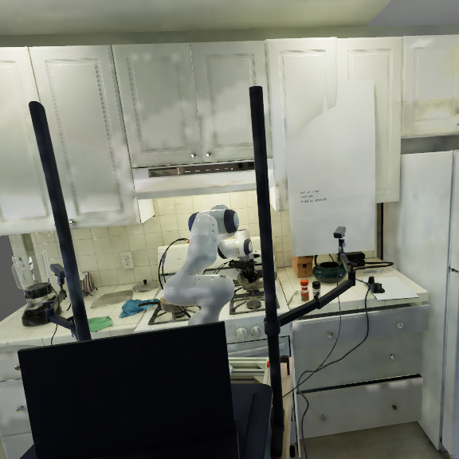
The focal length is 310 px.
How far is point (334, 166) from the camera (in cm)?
176.7
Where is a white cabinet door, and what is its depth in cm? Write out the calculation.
Location: (170, 84)
Endpoints: (122, 107), (196, 99)
Apparent span = sqrt((196 - 122)^2 + (107 - 99)^2) = 74 px
Actual span: about 37.8 cm
Depth = focal length * actual span / apparent span = 310 * 37.8 / 74 = 158.4 cm
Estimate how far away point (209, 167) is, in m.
1.694
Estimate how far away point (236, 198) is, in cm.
206.8
